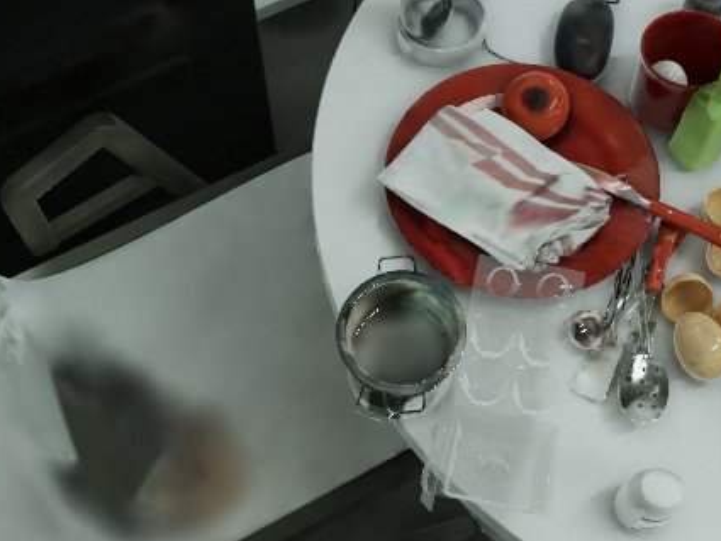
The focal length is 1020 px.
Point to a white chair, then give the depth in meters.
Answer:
(121,460), 1.140 meters

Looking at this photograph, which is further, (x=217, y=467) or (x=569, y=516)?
(x=217, y=467)

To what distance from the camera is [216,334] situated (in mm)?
1222

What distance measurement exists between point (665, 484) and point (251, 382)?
0.552m

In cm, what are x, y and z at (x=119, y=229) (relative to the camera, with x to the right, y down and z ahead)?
(-30.4, -5.1, 128.7)

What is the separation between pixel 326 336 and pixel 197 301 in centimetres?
16.7

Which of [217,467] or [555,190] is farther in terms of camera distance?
[217,467]

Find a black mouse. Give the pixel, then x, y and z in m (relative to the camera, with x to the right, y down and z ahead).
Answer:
[594,43], at (0.231, -0.223, 1.017)

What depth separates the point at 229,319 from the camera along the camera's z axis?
4.032ft

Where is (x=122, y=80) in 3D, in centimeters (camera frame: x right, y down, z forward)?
(-31.6, -25.2, 136.8)

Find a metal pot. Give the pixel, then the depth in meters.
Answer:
(426, 338), 0.857 meters

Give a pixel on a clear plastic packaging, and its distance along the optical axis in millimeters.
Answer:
(492, 382), 889 millimeters

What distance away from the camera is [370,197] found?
982mm

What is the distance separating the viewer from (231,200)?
1299mm

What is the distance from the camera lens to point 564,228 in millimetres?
875

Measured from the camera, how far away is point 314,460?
1146 mm

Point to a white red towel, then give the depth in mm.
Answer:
(506, 199), 899 mm

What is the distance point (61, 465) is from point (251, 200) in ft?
1.334

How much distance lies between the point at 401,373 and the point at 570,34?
1.324ft

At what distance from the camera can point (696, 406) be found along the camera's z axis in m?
0.882

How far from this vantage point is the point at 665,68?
96.9cm
